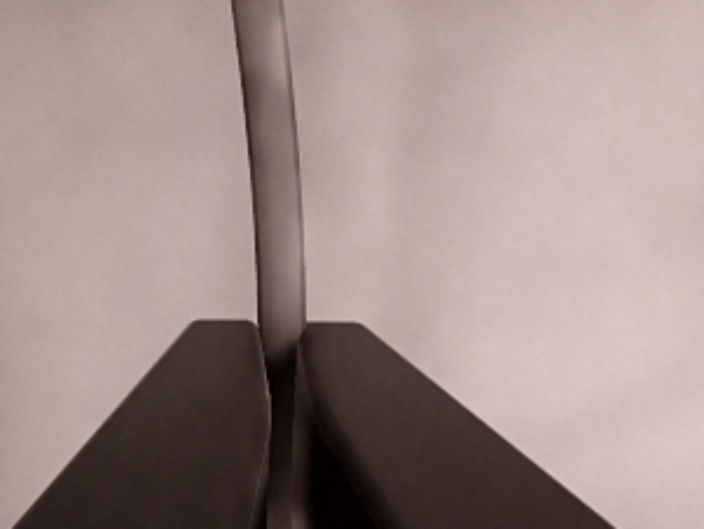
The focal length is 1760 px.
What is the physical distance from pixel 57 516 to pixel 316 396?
0.020 metres

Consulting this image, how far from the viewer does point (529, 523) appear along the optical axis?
7.9cm

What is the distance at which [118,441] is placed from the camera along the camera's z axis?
8.6cm

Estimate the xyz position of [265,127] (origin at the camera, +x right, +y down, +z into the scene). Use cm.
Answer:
(-0.5, -0.8, 9.7)

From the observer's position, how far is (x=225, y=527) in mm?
77

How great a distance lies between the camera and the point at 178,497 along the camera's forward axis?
8.0cm

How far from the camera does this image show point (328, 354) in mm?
100

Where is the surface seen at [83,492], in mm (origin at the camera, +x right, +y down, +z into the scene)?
(-12, 10, 80)

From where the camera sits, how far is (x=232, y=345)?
0.100 metres

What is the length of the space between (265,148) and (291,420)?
1.8 centimetres

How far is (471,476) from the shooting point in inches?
3.31

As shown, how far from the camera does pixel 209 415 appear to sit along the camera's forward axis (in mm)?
90

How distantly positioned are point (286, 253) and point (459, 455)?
0.019 metres

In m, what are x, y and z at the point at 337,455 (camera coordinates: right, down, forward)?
(-0.001, 0.009, 0.087)

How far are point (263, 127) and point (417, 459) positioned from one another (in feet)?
0.071

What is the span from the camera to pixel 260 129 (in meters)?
0.097
